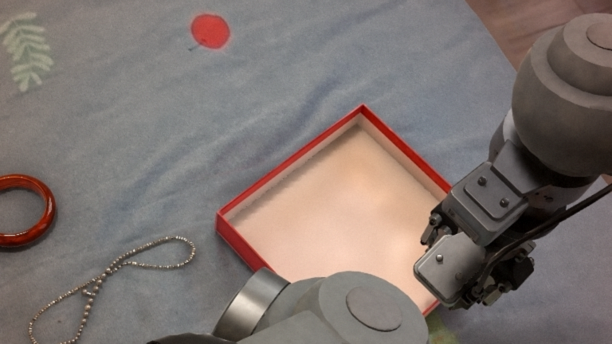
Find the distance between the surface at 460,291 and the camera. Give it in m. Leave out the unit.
0.631
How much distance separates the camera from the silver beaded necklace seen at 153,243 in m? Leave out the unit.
0.802
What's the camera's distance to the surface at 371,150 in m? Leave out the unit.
0.896
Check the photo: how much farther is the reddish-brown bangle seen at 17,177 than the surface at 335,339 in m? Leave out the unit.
0.459
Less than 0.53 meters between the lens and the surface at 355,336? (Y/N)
Y
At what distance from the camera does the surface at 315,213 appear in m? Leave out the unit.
0.849
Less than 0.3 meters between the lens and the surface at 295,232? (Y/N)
N
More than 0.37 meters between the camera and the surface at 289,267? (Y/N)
Y
